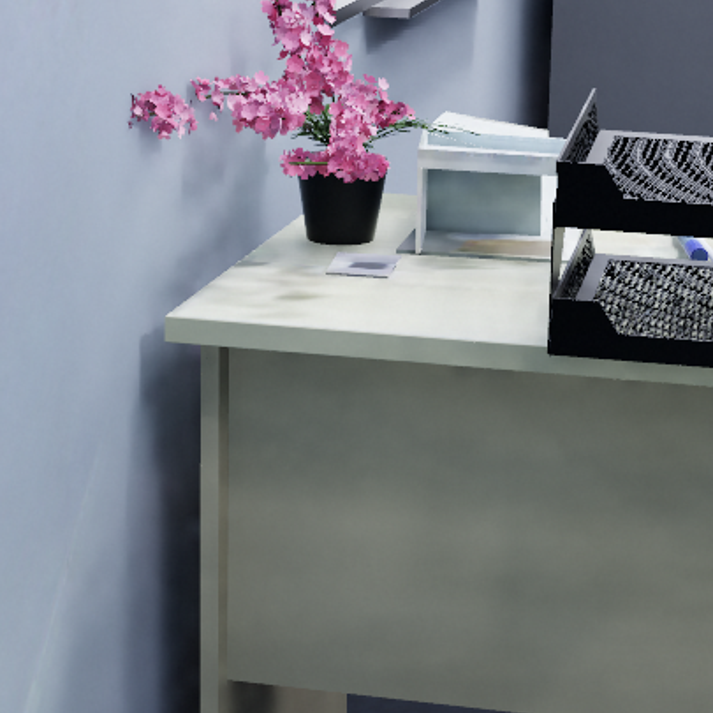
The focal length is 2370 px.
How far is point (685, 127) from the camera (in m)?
4.057
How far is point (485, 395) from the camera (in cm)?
219.3
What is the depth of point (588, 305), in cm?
202.7
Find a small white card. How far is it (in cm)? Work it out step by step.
Location: (381, 268)
Edge pixels: (331, 263), (396, 267)
Span in pixels = sqrt((396 - 331)**2 + (267 - 263)**2) = 65 px
Physical span ~ 6.6 cm
Depth = focal length * physical span / span in pixels = 2370 * 6.6 / 65 = 240.6 cm
